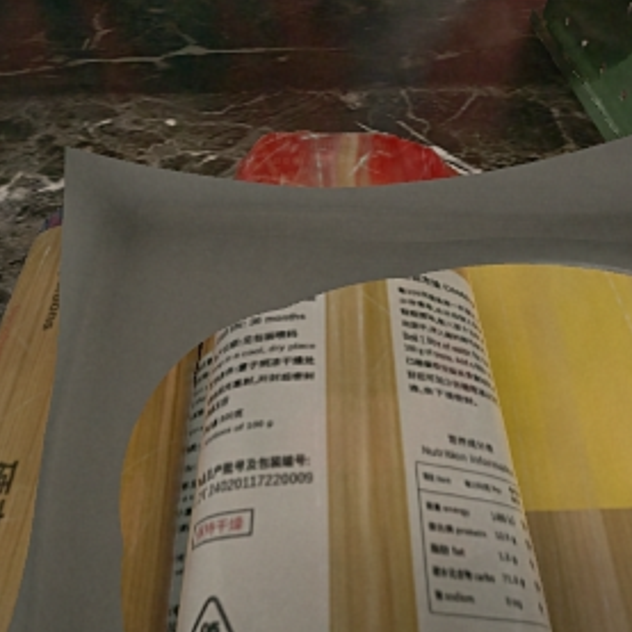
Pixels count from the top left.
Is the spot at (487, 427) less than 17 cm away from where the picture was taken?
yes

How far away from the viewer does the spot at (58, 215) sit (cm)? Leave out the unit.
22.3

The spot at (468, 621) and the spot at (628, 443): which is further from the camera?
spot at (628, 443)

depth of the spot at (462, 341)
Report lengths in cm. Leave out the unit.
13.5

